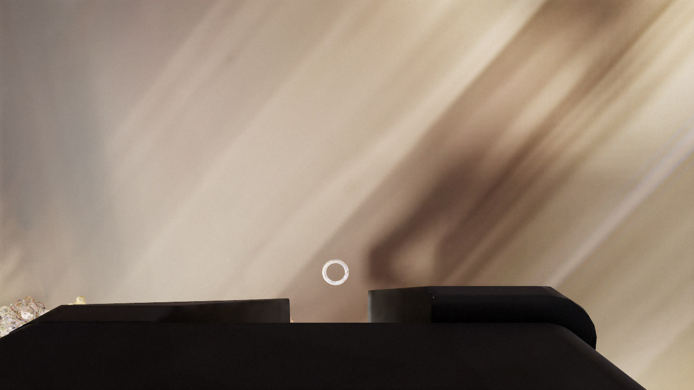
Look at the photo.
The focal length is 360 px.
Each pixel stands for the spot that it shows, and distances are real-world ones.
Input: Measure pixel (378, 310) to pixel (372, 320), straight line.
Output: approx. 0.5 inches
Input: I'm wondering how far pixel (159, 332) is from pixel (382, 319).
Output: approx. 2.0 inches
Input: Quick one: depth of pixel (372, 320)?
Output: approx. 3.9 inches
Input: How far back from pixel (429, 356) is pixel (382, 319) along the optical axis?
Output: approx. 1.7 inches
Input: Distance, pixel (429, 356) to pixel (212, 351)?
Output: approx. 0.9 inches
